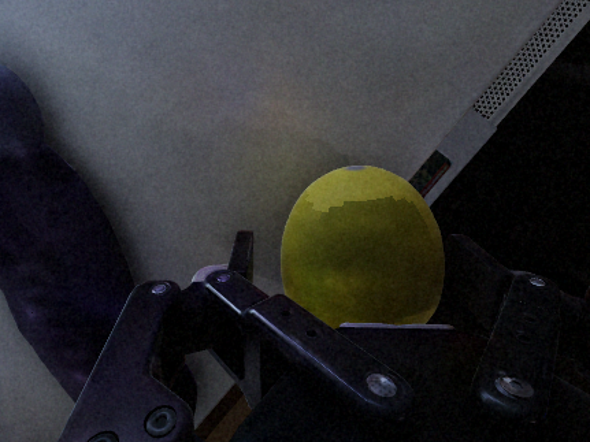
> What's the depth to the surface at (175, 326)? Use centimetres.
10.4 centimetres or so.
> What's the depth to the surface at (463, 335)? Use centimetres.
9.5 centimetres or so.
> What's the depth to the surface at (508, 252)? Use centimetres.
86.5 centimetres or so.
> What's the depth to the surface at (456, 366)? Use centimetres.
8.5 centimetres or so.
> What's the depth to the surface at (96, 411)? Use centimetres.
6.7 centimetres or so.
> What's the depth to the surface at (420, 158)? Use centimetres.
17.1 centimetres or so.
